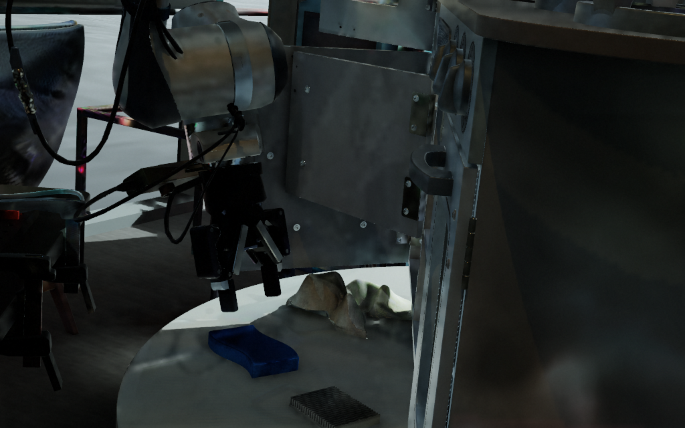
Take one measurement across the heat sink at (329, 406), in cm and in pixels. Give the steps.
True size: about 8.4 cm
Edges: (290, 406), (368, 406)
Size in pixels = 368 - 290 = 78 px
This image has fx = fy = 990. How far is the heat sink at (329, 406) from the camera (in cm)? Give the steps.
Distance = focal length * true size / size in pixels = 990 * 8.4 / 78 = 106.6 cm
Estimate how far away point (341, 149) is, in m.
1.19
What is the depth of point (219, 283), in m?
1.12
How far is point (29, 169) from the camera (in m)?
2.89
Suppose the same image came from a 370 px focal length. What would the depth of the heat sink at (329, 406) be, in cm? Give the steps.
Distance = focal length * true size / size in pixels = 370 * 8.4 / 78 = 39.8 cm
